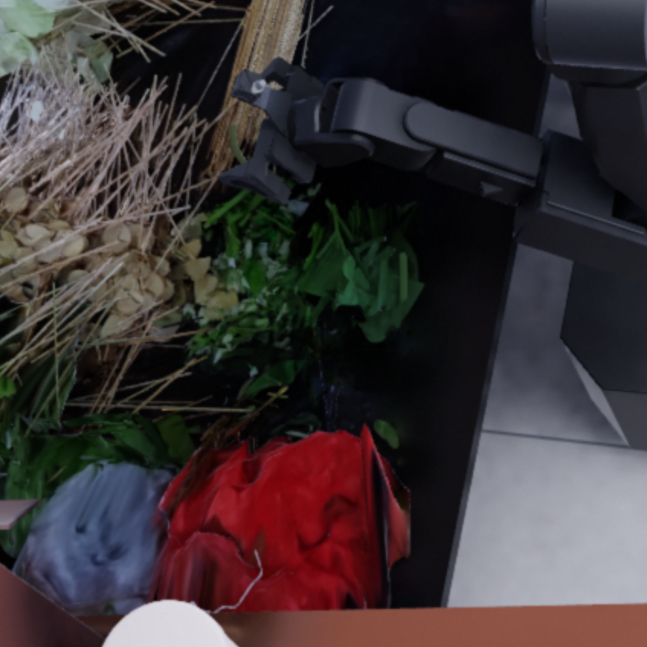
**Question:** distance camera the point at (183, 432)
**Answer:** 2.46 m

**Question:** depth from camera for the point at (128, 492)
**Answer:** 2.43 m

**Question:** how far away is the point at (353, 179) from the camera in this shot
**Answer:** 2.56 m

**Question:** What's the depth of the point at (32, 170) in this frame?
**Answer:** 2.53 m

